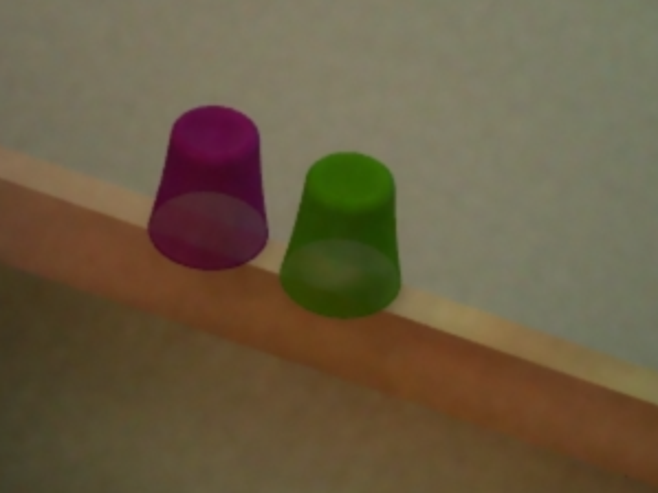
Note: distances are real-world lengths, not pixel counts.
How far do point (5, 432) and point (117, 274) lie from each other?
0.508 ft

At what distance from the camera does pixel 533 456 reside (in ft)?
9.282

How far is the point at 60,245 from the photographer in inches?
114.66

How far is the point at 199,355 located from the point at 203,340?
0.015m

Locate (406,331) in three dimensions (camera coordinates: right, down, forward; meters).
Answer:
(0.048, 0.053, 2.833)

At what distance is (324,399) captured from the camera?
2.852 metres

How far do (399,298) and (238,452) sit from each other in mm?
142

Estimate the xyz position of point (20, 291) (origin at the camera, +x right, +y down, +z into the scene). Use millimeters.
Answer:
(-198, 29, 2904)

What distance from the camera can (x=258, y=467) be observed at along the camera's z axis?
9.190ft

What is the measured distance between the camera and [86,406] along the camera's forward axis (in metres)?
2.830

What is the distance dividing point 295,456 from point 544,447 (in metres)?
0.160

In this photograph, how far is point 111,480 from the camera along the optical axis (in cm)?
278.2

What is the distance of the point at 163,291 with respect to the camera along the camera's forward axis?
289.9 cm

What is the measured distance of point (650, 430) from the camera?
2799mm

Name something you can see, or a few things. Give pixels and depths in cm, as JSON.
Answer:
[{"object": "green plastic cup", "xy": [340, 282], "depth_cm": 280.5}, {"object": "purple plastic cup", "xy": [218, 190], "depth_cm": 281.1}]
